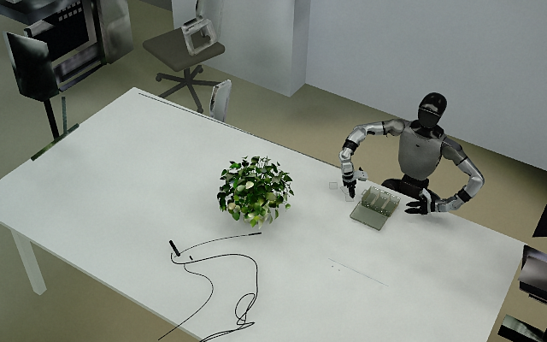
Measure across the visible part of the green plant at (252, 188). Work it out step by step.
Physical size ≈ 28.5 cm
Edges: (227, 169), (277, 207)
Size in the image = √((277 − 227)² + (207 − 169)²) = 63 px
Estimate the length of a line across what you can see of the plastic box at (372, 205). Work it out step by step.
Physical size ≈ 15.8 cm
Edges: (361, 200), (390, 215)
Size in the image = √((390 − 361)² + (215 − 200)²) = 33 px
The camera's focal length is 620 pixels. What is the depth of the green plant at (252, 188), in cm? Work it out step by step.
Distance = focal length × physical size ÷ size in the image = 620 × 28.5 ÷ 63 = 280.5 cm
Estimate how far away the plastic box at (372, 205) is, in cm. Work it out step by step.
Distance = focal length × physical size ÷ size in the image = 620 × 15.8 ÷ 33 = 296.8 cm
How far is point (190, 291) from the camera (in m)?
2.650
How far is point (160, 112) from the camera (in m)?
3.599
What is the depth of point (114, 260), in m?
2.767
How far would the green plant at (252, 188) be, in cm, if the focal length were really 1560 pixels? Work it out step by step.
Distance = focal length × physical size ÷ size in the image = 1560 × 28.5 ÷ 63 = 705.7 cm
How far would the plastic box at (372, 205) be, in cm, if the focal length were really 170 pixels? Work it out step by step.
Distance = focal length × physical size ÷ size in the image = 170 × 15.8 ÷ 33 = 81.4 cm
